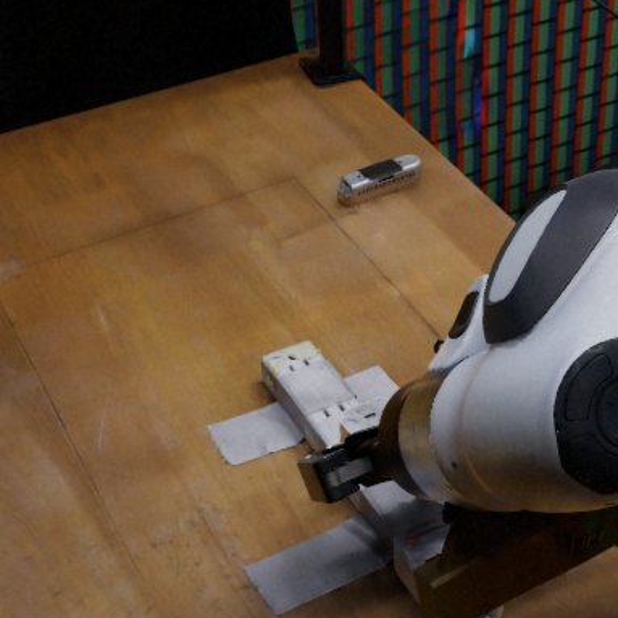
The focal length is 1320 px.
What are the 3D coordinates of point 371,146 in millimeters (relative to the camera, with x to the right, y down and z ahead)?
(63, -162, 1308)

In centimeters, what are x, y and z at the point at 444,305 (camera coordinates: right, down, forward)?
(11.4, -0.3, 111.3)

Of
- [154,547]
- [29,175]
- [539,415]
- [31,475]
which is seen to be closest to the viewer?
[539,415]

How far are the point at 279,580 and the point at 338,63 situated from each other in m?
0.672

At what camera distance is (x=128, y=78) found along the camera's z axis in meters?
1.438

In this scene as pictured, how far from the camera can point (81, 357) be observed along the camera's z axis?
1084 mm

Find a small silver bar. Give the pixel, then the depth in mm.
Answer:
(376, 179), 1222 mm

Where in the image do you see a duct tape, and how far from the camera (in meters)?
[315, 383], 1.004 meters

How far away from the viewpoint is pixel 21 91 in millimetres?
1375

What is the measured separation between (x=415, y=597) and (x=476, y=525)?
0.147m

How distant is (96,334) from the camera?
1105 millimetres

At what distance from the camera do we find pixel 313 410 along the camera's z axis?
981 millimetres

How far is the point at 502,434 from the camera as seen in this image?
0.616m

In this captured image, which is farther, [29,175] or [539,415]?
[29,175]

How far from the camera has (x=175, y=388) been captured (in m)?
1.051

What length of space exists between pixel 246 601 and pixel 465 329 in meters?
0.272

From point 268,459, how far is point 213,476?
0.141 ft

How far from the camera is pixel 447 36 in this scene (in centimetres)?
172.3

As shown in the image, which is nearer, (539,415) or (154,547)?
(539,415)
